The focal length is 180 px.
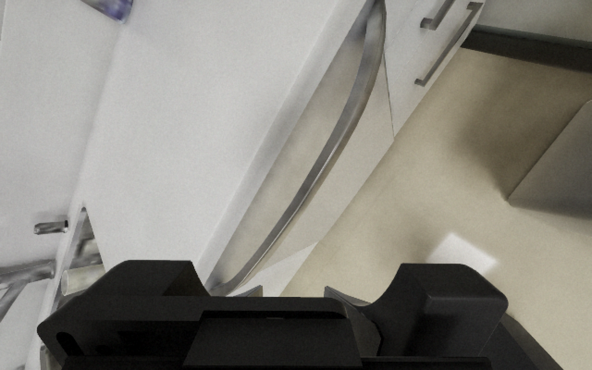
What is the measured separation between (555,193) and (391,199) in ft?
1.568

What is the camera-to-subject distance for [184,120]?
0.298 m

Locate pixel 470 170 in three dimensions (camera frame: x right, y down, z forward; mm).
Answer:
(733, -60, 771)

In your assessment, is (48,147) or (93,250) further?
(93,250)

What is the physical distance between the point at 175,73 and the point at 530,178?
1.095 m

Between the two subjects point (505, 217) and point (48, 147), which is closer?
point (48, 147)

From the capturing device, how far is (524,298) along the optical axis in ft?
2.213

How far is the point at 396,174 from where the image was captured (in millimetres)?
907

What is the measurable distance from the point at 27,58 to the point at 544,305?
167.4 cm

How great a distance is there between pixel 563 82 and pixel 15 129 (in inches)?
66.78

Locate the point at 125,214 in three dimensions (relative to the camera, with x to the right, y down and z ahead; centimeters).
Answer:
(-36.4, 6.2, 39.1)

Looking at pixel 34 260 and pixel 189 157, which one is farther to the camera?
pixel 34 260

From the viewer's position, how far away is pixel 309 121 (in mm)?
280

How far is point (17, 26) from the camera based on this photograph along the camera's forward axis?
0.389 meters

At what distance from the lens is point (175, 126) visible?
0.311 metres

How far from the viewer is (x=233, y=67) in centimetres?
24.6

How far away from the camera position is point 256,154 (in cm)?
21.9
